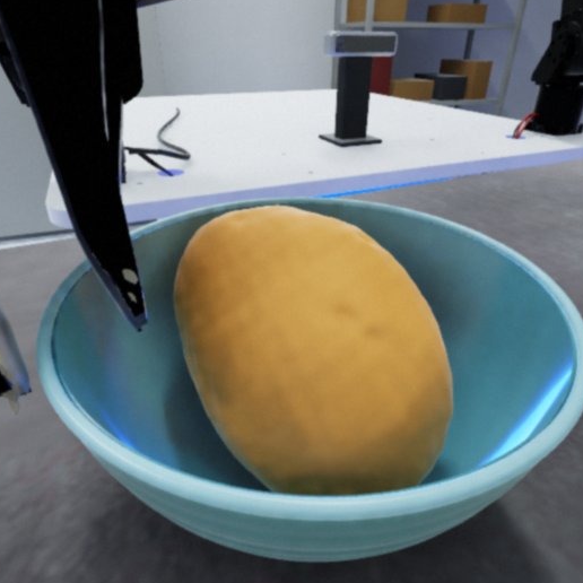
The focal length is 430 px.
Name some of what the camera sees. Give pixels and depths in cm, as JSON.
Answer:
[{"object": "orange brown potato", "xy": [301, 403], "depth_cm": 8.0}]

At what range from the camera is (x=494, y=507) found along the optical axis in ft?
0.39

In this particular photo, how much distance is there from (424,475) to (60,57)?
0.11 m

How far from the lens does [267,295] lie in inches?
3.64

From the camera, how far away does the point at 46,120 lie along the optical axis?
0.246 ft

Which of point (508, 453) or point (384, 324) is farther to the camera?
point (384, 324)

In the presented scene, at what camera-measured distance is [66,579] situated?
4.06 inches

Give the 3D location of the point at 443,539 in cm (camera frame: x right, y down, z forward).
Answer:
(3.8, 6.2, 11.1)

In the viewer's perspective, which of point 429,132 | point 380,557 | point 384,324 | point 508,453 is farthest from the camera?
point 429,132

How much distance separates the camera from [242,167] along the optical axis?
16.65 inches

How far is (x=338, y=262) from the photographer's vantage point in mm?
96

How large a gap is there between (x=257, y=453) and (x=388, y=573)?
50 mm

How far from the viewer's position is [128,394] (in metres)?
0.11

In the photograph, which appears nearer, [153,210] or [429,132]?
[153,210]

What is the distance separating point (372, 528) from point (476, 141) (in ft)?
1.88

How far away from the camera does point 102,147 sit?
0.08m

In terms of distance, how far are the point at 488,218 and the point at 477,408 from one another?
0.23m

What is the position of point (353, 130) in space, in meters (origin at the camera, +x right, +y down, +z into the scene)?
(0.076, -0.200, 0.516)
